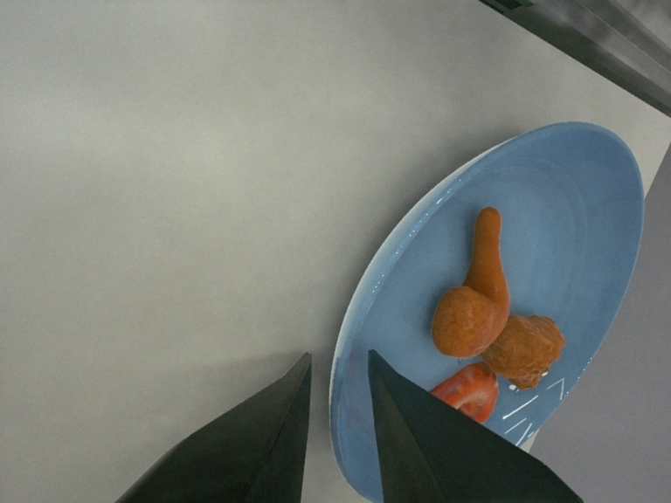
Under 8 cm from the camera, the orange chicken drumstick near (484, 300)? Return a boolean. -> false
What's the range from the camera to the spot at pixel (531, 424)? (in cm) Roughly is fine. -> About 19 cm from the camera.
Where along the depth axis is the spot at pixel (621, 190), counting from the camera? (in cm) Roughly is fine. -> About 14 cm from the camera.
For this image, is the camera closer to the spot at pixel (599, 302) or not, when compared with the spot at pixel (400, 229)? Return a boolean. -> false
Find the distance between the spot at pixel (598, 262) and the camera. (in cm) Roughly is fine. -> Around 17 cm.
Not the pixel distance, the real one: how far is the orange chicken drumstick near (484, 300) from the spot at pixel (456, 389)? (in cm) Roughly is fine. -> It's about 7 cm.
